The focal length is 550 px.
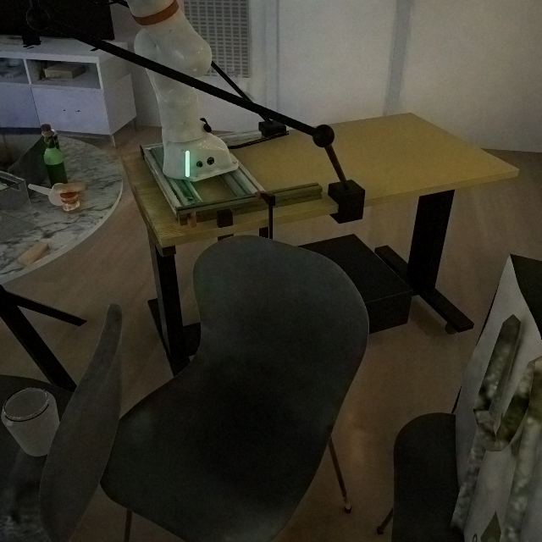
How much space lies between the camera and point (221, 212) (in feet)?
4.62

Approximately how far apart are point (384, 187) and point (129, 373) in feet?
3.65

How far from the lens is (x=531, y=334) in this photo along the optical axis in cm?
86.1

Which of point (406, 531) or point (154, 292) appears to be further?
point (154, 292)

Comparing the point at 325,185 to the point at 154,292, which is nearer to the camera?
the point at 325,185

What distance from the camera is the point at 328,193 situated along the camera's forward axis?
1580mm

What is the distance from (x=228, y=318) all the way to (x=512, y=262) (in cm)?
65.0

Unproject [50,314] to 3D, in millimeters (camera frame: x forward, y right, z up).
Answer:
(2061, -829, -164)

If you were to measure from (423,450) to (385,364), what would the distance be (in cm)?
88.2

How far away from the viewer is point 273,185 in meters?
1.63

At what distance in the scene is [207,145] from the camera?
156.4 cm

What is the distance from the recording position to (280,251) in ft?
3.88

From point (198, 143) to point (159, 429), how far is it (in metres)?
0.79

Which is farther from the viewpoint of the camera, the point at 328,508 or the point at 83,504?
the point at 328,508

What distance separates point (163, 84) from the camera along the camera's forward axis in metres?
1.47

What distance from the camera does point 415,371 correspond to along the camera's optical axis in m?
2.00

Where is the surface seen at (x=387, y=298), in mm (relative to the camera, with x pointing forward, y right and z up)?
(1955, 415, -98)
